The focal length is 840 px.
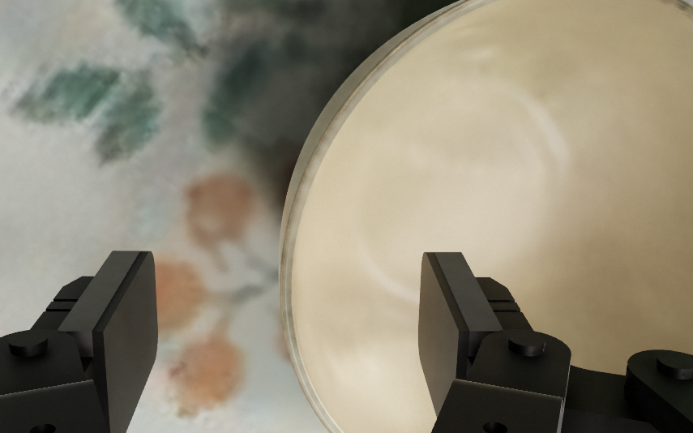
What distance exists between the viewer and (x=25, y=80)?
0.614 ft

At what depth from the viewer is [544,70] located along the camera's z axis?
0.699 ft

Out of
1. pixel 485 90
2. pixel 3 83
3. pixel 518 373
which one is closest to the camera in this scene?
pixel 518 373

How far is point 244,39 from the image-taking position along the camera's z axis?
19.9cm

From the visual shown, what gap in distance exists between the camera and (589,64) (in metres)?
0.207

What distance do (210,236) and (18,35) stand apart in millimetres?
65

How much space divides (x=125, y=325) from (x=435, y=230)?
110 millimetres

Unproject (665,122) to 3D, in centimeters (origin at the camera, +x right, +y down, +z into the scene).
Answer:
(7.8, -2.3, 20.7)

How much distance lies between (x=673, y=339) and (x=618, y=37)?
77 millimetres

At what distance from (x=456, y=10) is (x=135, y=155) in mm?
87

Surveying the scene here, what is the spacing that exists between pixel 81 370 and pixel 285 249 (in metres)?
0.058

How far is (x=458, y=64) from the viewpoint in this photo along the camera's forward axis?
209 mm

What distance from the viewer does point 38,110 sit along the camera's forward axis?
0.190m

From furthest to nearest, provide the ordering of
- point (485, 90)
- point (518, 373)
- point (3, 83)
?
1. point (485, 90)
2. point (3, 83)
3. point (518, 373)

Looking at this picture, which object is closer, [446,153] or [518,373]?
[518,373]

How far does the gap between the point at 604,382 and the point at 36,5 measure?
5.53 inches

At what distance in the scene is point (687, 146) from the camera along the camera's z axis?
0.206 meters

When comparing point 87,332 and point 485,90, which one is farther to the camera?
point 485,90

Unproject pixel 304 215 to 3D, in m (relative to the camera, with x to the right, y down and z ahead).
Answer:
(-0.010, 0.000, 0.198)

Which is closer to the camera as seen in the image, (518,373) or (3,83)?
(518,373)

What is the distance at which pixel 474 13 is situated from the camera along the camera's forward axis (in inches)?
7.15

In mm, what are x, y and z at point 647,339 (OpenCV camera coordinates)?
(77, 31, 216)

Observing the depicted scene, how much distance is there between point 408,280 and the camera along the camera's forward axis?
0.745ft
